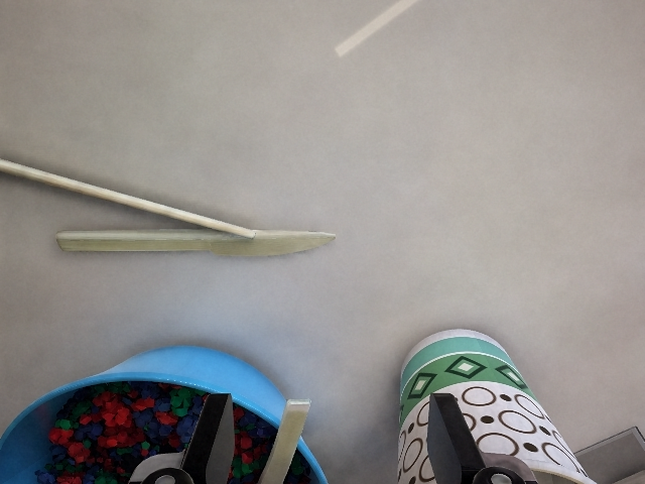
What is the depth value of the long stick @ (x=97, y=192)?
273 millimetres.
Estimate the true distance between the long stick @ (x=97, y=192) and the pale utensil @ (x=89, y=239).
29 millimetres.
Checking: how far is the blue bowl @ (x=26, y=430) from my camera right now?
275 millimetres.
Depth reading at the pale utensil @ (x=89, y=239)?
287 millimetres.
